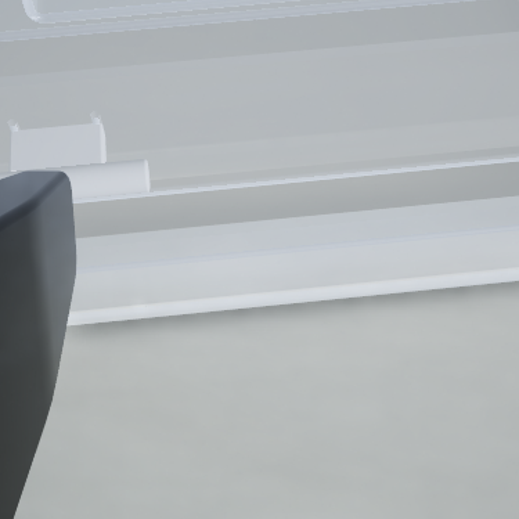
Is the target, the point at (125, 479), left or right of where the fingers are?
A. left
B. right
A
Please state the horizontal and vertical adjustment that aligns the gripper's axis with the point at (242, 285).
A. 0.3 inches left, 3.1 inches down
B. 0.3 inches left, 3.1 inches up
A
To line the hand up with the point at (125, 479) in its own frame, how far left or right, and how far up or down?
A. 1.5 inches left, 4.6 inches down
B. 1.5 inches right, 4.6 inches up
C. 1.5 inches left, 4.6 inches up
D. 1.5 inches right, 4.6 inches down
A
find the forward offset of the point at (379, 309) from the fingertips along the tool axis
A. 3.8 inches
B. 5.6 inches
B
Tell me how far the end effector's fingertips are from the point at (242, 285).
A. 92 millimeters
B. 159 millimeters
B
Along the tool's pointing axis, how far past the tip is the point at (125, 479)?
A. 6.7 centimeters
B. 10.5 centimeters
B
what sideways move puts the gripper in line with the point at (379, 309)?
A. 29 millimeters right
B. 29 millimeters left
A
